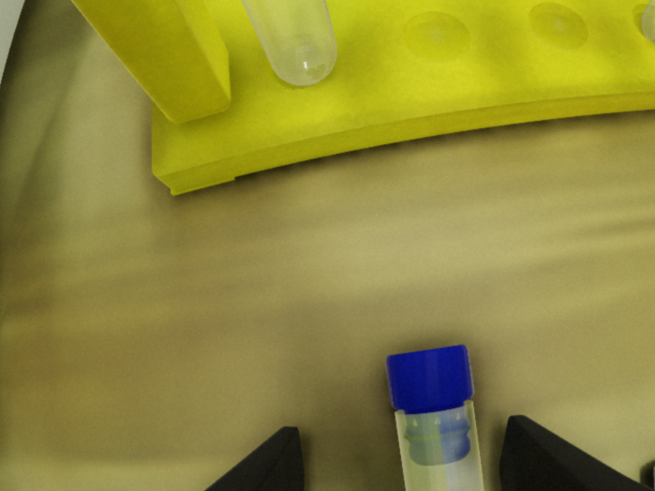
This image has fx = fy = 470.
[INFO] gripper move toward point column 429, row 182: 0.01 m to the right / 0.04 m up / 0.04 m forward
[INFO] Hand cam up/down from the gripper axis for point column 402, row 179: up
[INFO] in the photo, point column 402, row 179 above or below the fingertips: above
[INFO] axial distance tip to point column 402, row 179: 0.04 m
